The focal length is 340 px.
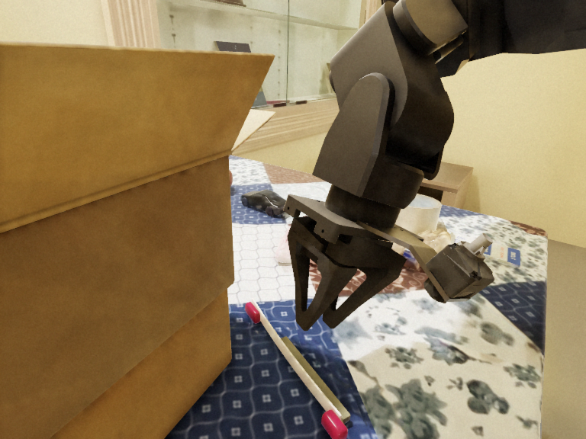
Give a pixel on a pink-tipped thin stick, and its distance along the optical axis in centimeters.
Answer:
(336, 425), 25.0 centimeters

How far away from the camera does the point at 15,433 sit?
0.146 m

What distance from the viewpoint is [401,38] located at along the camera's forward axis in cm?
24.1

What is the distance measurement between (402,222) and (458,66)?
0.747ft

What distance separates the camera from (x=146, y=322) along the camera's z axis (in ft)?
0.654

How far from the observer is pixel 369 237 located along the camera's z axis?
9.43 inches

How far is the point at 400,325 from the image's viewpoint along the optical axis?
0.369 m

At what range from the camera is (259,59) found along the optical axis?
181 millimetres

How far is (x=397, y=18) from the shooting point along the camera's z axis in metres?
0.239

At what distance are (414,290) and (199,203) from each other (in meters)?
0.312

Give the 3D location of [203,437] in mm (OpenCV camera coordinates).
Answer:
(-66, 162, 254)

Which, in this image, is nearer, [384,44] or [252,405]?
[384,44]

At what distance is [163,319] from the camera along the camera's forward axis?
0.212 meters

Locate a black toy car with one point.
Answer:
(264, 197)

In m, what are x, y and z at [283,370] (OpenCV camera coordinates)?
(-0.009, 0.137, 0.312)

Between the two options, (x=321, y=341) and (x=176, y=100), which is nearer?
(x=176, y=100)

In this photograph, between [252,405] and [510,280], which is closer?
[252,405]

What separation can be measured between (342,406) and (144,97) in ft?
0.848

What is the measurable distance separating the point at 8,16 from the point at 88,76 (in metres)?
0.745
